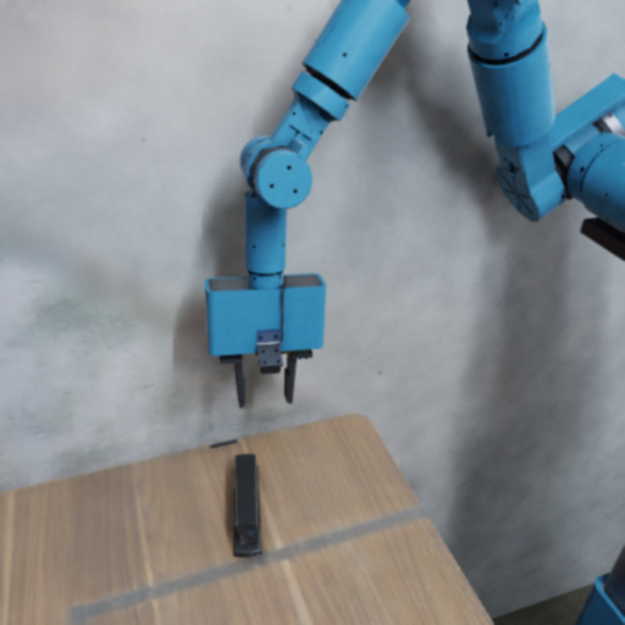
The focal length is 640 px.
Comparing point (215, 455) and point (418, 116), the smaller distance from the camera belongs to point (418, 116).
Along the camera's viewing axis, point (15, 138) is 0.687 metres out.
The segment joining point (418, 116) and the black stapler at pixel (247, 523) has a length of 0.573 metres.
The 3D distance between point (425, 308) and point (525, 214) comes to 0.216 metres.
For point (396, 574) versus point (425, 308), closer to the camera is point (396, 574).
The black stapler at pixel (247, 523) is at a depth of 0.836 metres.
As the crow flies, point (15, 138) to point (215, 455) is 0.545 metres.
